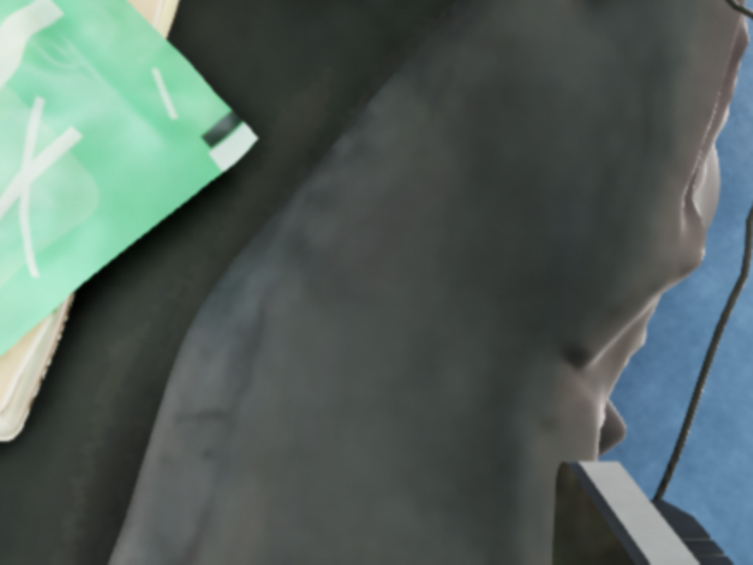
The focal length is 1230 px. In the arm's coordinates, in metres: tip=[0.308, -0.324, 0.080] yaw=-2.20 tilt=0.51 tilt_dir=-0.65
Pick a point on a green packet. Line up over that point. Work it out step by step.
Green packet: at (43, 155)
Going straight down, the gripper lands at: (227, 548)
Gap right in the picture ≈ -0.039 m
Gap up in the picture ≈ 0.081 m
Picture right, in the arm's axes = (cos(yaw), sin(yaw)) = (cos(-2.20), sin(-2.20)) = (-0.589, -0.808)
Picture up, in the arm's axes = (-sin(yaw), cos(yaw)) = (0.808, -0.589)
Move = gap right × picture right + gap up × picture up = -0.039 × (-0.589, -0.808) + 0.081 × (0.808, -0.589) = (0.088, -0.016) m
Target = tip + move = (0.308, -0.324) + (0.088, -0.016) = (0.396, -0.340) m
Distance to move = √(0.088² + (-0.016)²) = 0.089 m
Lined up before the move (within 0.02 m)? 0.089 ≥ 0.02, so no
